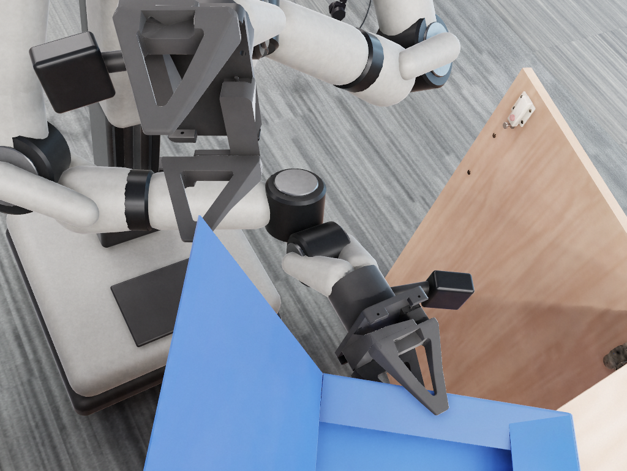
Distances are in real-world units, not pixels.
[request] What is the Euclidean distance between point (87, 8) and point (357, 263)?
[reply] roughly 50.1 cm
[request] Identify whichever of point (477, 268) and point (400, 464) lies farther from the camera.
[reply] point (477, 268)
[request] From the camera, how far is point (357, 263)?
[reply] roughly 60.1 cm
[request] How far into the scene is point (171, 147), counting from the camera?
[reply] roughly 180.4 cm
[request] What's the range from the camera to point (87, 8)?
[reply] roughly 80.4 cm
[request] I need to know which is nearer the camera, point (431, 387) or point (297, 17).
[reply] point (297, 17)
[request] Now find how far point (297, 17) is from point (400, 464).
[reply] roughly 40.2 cm
[request] I want to know how far point (431, 387) is from point (477, 268).
[reply] roughly 33.5 cm
